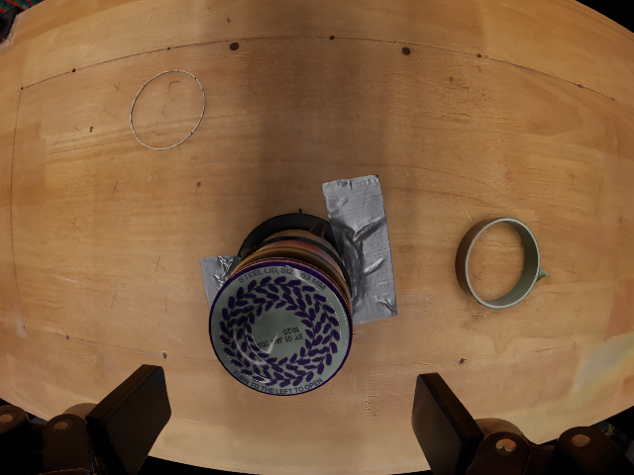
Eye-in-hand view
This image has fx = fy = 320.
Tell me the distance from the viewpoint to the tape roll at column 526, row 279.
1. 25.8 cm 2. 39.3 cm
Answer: 1
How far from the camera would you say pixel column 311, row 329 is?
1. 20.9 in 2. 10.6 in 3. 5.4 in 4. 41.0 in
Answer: 3
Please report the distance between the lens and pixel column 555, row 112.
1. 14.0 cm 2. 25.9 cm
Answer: 2
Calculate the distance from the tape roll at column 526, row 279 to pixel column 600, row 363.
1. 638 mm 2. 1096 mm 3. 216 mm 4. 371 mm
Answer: 3
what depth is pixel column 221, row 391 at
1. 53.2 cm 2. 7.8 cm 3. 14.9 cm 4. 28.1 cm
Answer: 4
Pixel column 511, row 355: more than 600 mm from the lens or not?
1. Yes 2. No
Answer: 2
